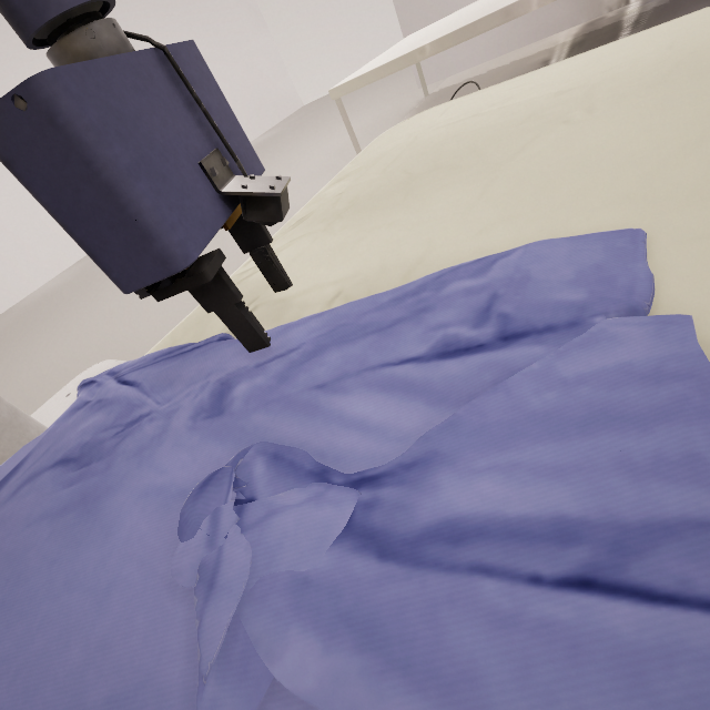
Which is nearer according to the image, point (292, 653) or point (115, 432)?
point (292, 653)

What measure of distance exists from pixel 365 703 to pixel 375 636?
1.5 cm

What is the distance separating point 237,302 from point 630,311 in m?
0.20

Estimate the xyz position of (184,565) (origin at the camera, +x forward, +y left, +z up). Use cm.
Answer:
(16.2, 6.8, -8.4)

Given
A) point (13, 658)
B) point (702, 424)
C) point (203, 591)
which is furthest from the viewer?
point (13, 658)

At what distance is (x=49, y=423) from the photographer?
0.77m

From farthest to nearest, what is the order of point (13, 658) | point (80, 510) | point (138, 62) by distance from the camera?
point (80, 510) → point (138, 62) → point (13, 658)

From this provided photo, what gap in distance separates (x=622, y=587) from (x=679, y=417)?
56mm

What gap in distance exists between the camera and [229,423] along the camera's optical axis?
0.23 meters

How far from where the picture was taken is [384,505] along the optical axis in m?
0.15

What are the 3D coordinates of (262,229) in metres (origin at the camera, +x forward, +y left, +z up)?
(0.290, 0.066, 0.090)

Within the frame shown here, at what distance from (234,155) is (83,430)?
225 mm

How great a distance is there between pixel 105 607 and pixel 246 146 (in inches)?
10.67

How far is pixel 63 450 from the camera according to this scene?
0.958ft

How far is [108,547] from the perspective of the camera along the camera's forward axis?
0.20m

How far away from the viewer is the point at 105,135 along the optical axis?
0.530 ft

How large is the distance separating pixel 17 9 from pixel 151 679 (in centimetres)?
27.0

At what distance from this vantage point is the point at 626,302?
17.5cm

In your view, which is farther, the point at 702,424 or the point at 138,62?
the point at 138,62

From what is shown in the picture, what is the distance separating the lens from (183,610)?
155 mm

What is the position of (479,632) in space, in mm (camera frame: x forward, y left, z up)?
(106, -33, -73)

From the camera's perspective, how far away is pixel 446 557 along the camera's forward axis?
0.407ft
